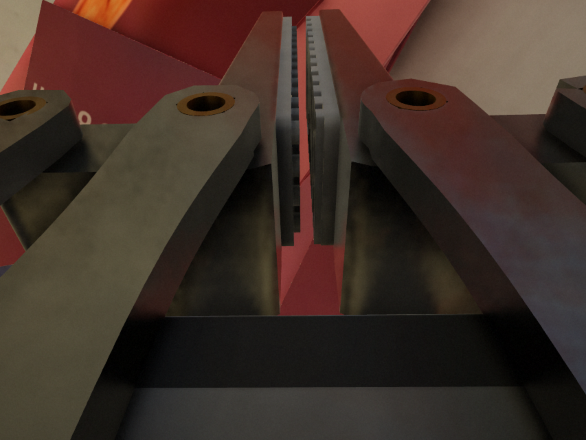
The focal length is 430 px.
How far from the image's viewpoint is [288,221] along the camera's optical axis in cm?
6.3

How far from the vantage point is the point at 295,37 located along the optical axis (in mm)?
88

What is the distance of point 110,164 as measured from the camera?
0.035 meters

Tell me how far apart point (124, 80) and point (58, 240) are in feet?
0.639

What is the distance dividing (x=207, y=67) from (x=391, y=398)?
0.178 m

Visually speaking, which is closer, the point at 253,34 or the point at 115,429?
the point at 115,429

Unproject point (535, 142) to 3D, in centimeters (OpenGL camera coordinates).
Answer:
(2.6, 0.8, -4.5)

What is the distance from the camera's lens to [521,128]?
0.158ft

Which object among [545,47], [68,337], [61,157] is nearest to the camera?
[68,337]

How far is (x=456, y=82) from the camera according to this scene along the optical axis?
0.171 meters

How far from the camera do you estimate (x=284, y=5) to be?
0.530 ft

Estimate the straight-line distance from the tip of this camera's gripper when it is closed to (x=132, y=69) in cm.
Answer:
12.7

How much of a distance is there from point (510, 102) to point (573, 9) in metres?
0.036

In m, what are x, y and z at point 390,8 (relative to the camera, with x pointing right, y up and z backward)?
(0.033, 0.072, -0.146)

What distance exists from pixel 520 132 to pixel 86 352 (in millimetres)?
47

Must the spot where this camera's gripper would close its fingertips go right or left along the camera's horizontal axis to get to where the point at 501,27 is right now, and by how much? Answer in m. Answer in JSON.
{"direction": "right", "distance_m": 0.077}

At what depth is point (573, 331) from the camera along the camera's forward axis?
0.069 ft

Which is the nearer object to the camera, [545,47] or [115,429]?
[115,429]

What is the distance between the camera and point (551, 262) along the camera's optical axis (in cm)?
2.5

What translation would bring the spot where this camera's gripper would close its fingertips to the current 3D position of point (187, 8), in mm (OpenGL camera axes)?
(-48, 55, -82)

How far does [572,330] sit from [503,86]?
0.547 ft

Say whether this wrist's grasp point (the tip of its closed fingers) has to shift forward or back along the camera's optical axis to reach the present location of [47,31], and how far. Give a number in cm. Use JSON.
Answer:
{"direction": "forward", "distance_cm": 11.9}

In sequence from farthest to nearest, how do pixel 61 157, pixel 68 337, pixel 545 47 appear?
pixel 545 47
pixel 61 157
pixel 68 337

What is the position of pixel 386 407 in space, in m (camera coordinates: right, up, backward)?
(0.005, -0.010, -0.023)

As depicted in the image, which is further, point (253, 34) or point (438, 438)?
point (253, 34)

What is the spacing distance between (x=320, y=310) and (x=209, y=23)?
0.127 m

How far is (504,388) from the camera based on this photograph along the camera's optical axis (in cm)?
2.4
